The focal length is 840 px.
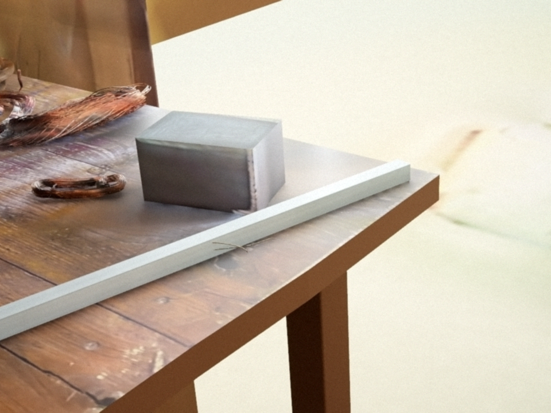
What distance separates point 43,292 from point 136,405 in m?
0.141

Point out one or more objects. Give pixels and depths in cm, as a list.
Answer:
- copper wire tuft [51, 128]: 103.3 cm
- long light grey bar [1, 327]: 64.6 cm
- grey rectangular box [233, 156]: 79.9 cm
- small copper coil [52, 193]: 87.8 cm

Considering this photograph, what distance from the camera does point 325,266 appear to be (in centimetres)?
74.3

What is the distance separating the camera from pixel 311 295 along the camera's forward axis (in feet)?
2.414

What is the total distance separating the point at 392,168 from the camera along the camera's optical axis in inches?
33.67

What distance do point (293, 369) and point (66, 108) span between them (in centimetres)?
43.9

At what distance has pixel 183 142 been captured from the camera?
32.08 inches

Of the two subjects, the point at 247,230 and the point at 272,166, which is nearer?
the point at 247,230

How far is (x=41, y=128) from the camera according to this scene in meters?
1.031

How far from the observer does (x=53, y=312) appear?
0.670 m

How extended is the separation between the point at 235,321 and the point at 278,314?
0.054 metres

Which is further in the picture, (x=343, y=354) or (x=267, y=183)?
(x=343, y=354)

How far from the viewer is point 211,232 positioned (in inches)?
29.70

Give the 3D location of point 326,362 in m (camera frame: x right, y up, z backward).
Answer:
(0.060, -0.185, -0.996)

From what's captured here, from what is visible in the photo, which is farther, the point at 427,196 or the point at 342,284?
the point at 342,284

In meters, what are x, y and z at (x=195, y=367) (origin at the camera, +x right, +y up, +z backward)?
(-0.061, -0.123, -0.639)

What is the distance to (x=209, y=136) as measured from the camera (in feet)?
2.703

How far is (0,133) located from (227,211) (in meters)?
0.393
